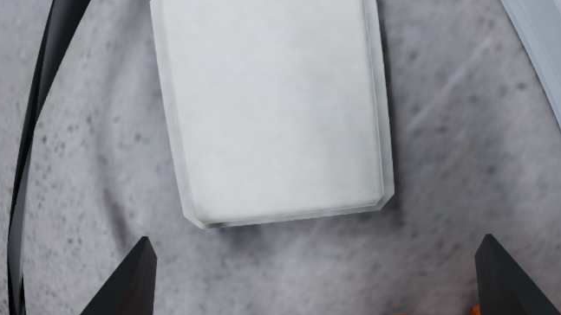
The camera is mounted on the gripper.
Query: Current distance from fingertips to the white block located at x=305, y=52? (Unit: mm)
Result: 56
Query: How far past the fingertips, in the pointing direction, is the spot at x=459, y=216? (Unit: mm)
Result: 37
Query: Tell me the sideways distance I'd have to cover to line up with the spot at x=343, y=108. (Unit: mm) Positive means right.
Result: 8
Query: How far ahead of the fingertips, in the direction they point, is the spot at x=343, y=108? (Unit: mm)
Result: 38
Query: Test item: indicate whether the spot at x=459, y=216 is located left or right of the gripper.
Result: right
